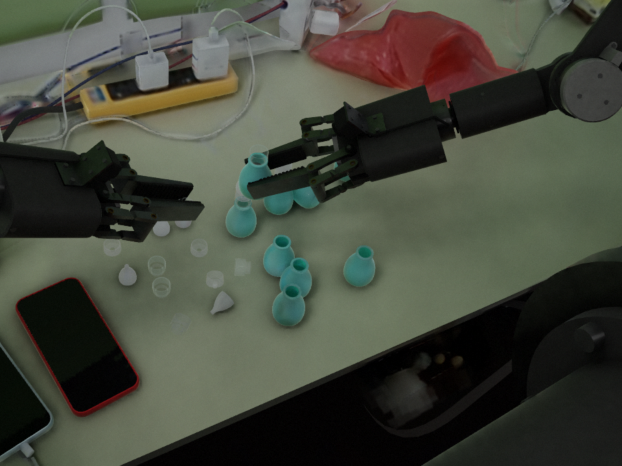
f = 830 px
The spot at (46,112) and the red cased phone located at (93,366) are 368 mm apart.
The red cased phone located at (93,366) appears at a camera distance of 865 mm.
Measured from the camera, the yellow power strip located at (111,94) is 1076 mm away.
